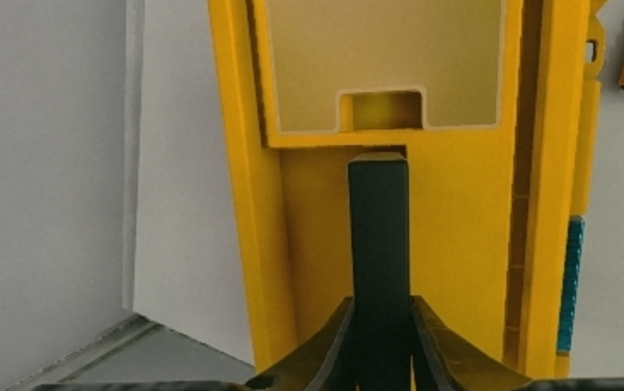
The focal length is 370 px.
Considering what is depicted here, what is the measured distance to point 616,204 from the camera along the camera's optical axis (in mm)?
256

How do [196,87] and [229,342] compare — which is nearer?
[196,87]

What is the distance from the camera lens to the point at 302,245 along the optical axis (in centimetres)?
19.8

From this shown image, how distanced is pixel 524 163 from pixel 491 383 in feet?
0.340

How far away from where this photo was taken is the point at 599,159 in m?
0.258

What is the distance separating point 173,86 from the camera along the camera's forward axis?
42.9 centimetres

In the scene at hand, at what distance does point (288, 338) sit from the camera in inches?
8.04

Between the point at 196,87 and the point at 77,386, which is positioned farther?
the point at 196,87

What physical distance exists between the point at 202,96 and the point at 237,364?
0.354 metres

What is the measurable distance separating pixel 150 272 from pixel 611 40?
20.74 inches

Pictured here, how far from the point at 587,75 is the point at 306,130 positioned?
0.126m

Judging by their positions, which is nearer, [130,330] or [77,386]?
[77,386]

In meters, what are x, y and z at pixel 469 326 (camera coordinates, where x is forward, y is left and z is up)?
(0.147, -0.069, -0.057)

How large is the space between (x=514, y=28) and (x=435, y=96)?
35mm

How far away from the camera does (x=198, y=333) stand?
48.5 centimetres

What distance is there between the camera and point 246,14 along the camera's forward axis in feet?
0.575

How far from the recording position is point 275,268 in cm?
19.4

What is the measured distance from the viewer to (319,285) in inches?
7.80

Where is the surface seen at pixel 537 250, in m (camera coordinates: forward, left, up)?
(0.128, -0.087, -0.021)

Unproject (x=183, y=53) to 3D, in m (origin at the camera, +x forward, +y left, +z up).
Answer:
(0.416, 0.121, 0.138)

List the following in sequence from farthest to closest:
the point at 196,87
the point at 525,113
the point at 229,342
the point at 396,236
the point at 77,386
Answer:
the point at 229,342
the point at 196,87
the point at 525,113
the point at 396,236
the point at 77,386

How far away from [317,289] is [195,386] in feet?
0.550

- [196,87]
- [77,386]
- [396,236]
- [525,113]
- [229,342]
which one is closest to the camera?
[77,386]
